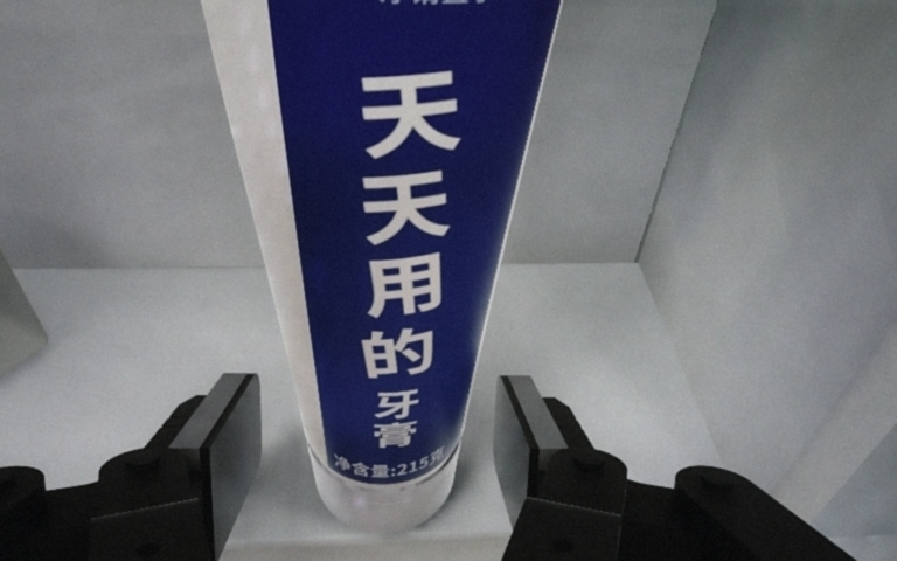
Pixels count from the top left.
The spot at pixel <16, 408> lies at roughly 175 millimeters from the camera.
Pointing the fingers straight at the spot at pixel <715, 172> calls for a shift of 86 millimeters right and 50 millimeters up.
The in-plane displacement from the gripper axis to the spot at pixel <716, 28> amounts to 86 millimeters right and 85 millimeters up.
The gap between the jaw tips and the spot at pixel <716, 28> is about 128 millimeters.
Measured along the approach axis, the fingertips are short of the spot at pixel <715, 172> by 35 millimeters.
